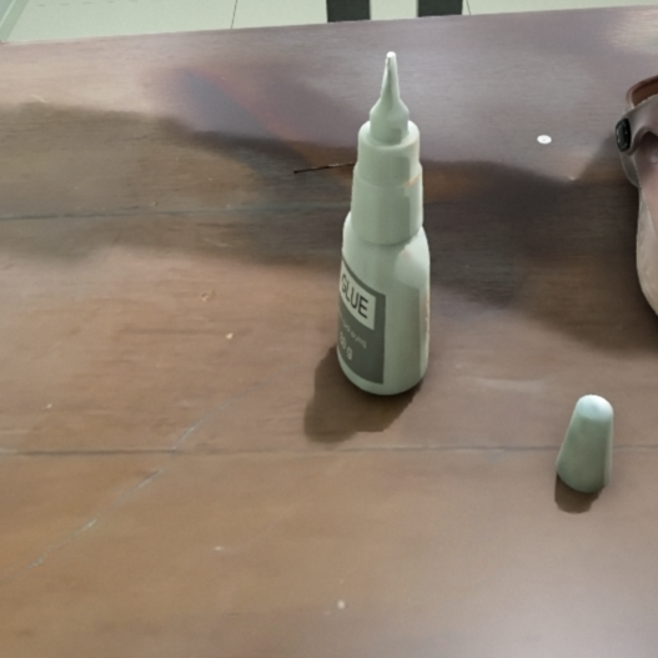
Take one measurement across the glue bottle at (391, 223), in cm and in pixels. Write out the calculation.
Actual span ≈ 2.8 cm
Edge pixels: (344, 223), (422, 223)
Span in pixels = 422 − 344 = 78 px
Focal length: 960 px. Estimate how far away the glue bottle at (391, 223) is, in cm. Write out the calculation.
Distance = focal length × actual span ÷ span in pixels = 960 × 2.8 ÷ 78 = 34.5 cm
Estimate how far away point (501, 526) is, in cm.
30.2
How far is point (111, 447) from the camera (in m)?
0.341
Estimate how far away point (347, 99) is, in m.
0.506
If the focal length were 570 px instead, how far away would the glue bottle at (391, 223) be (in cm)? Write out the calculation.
Distance = focal length × actual span ÷ span in pixels = 570 × 2.8 ÷ 78 = 20.5 cm
